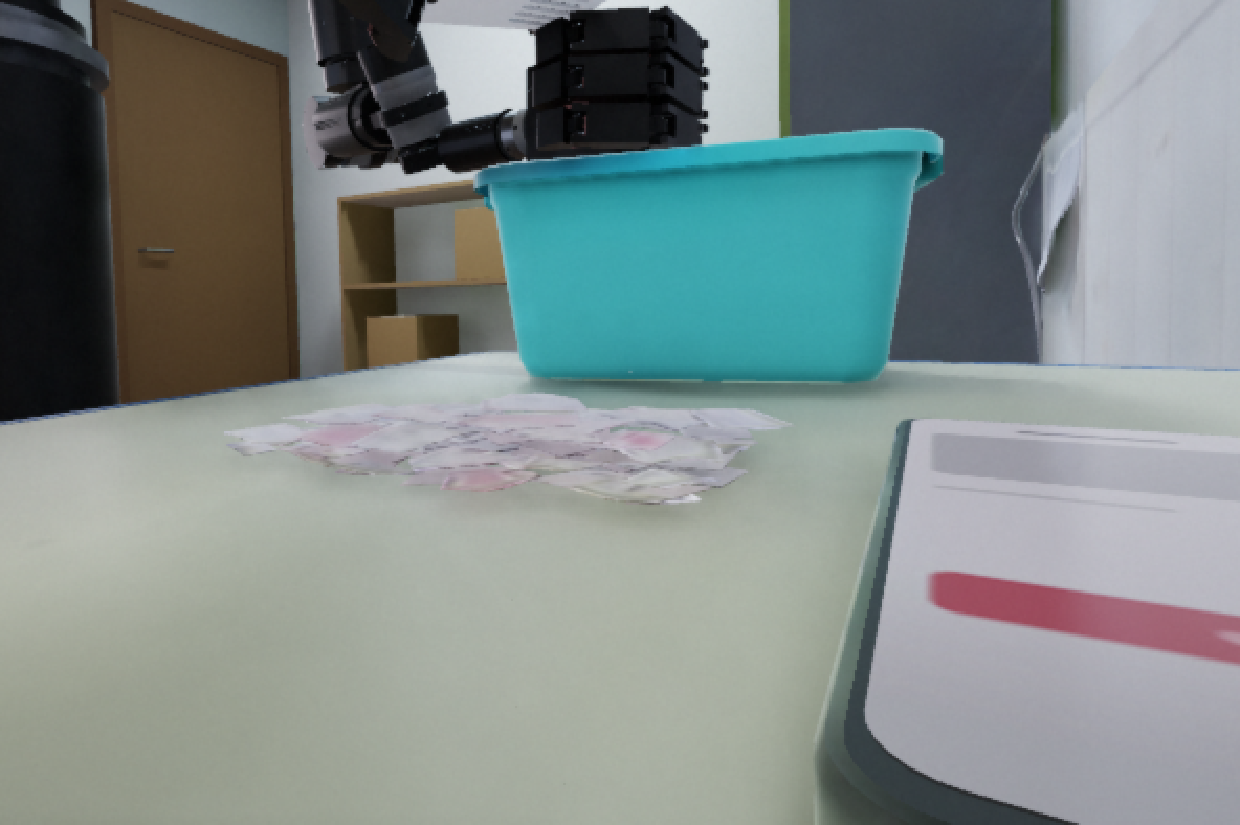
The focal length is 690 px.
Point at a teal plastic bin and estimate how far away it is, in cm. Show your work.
Position in the image: (675, 248)
Endpoints: (507, 288), (904, 252)
Size in the image = sqrt((904 - 507)^2 + (288 - 252)^2) = 399 px
Real size ≈ 17.9 cm
Distance = focal length * real size / size in the image = 690 * 17.9 / 399 = 31.0 cm
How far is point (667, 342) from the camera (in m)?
0.324
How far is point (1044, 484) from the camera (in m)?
0.118
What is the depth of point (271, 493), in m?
0.161
